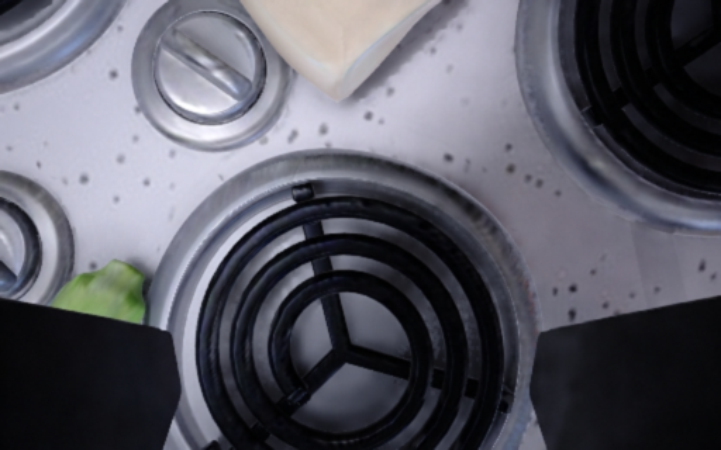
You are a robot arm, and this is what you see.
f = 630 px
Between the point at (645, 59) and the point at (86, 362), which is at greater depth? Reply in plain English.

Of the point at (645, 59) and the point at (86, 362), the more remote from the camera is the point at (645, 59).

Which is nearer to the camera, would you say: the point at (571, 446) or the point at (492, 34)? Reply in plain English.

In the depth comparison of the point at (571, 446) and the point at (492, 34), the closer one is the point at (571, 446).

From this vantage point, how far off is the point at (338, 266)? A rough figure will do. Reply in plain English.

The point at (338, 266) has a depth from the camera of 21 cm.

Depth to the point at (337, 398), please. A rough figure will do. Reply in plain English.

In camera coordinates, the point at (337, 398) has a depth of 21 cm.

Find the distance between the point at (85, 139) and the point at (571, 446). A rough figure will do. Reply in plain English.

The segment joining the point at (85, 139) and the point at (571, 446) has a length of 19 cm.

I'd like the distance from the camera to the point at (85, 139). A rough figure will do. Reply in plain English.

Along the camera's viewing axis, the point at (85, 139) is 21 cm out.

